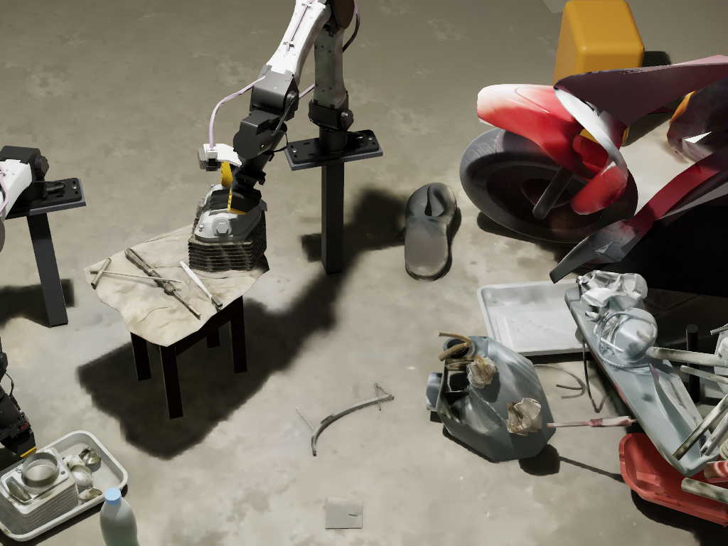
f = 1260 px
Quick one: depth of the thin curved strip at pixel (360, 404), in meters? Round it. Just the number. 2.7
Quick one: depth of the grey plastic container at pixel (508, 402), in meters? Round it. Just the number. 2.6
Quick one: depth of the grey square at pixel (338, 508), in meters? Round it. Just the number. 2.6
Quick one: depth of the grey cylinder block at pixel (45, 492), in meters? Round it. Just the number. 2.5
Quick one: depth of the dark grey shoe at pixel (430, 217), in meters? Round it. Just the number. 3.1
Quick one: depth of the surface at (38, 534), in meters? Round it. Just the number. 2.5
What distance separates the surface at (5, 146) from the camera, in meters? Round it. Just the number. 2.6
The grey cylinder block at pixel (45, 492) to the dark grey shoe at pixel (430, 217), how far, in meters? Round it. Just the number. 1.1
